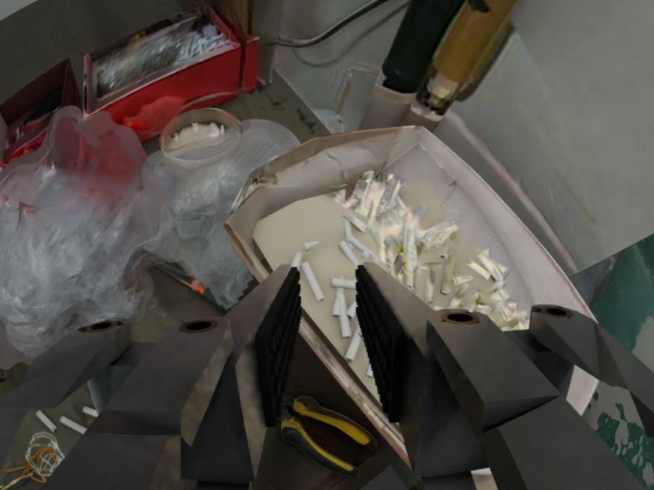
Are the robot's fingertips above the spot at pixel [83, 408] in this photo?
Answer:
yes
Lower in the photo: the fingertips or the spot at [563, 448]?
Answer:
the spot at [563, 448]
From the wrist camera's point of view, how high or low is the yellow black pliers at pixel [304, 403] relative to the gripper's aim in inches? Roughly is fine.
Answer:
down by 7
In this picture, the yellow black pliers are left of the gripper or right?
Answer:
left
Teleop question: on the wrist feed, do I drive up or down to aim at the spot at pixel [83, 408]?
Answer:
down
